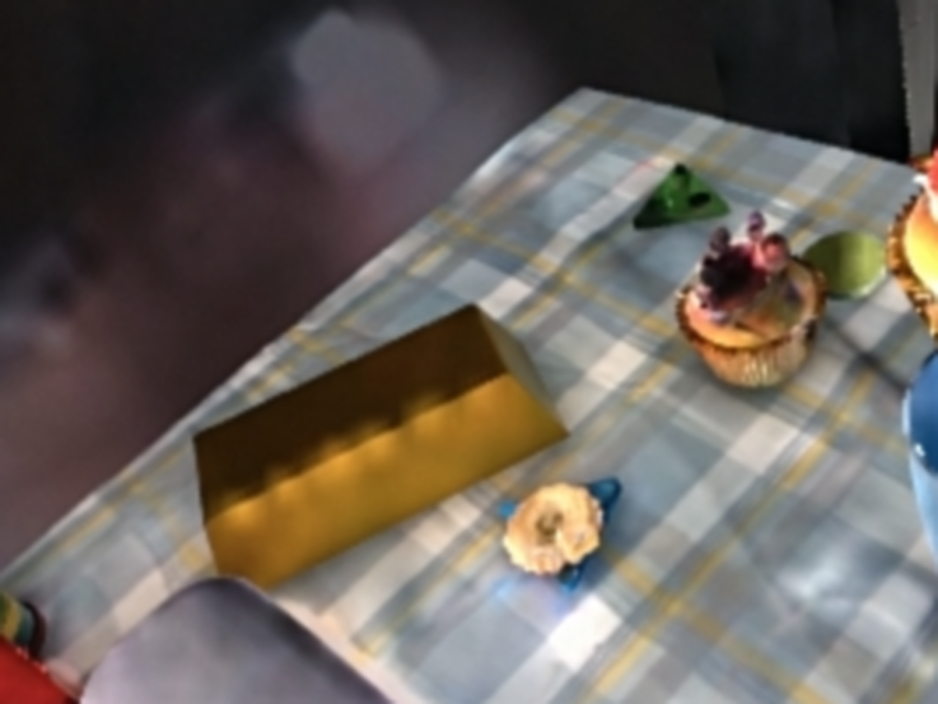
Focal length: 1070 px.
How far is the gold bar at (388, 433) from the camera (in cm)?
45.2
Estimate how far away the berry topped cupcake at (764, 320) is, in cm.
48.0
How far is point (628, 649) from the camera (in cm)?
40.5
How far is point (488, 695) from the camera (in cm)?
40.6
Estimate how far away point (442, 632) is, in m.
0.431
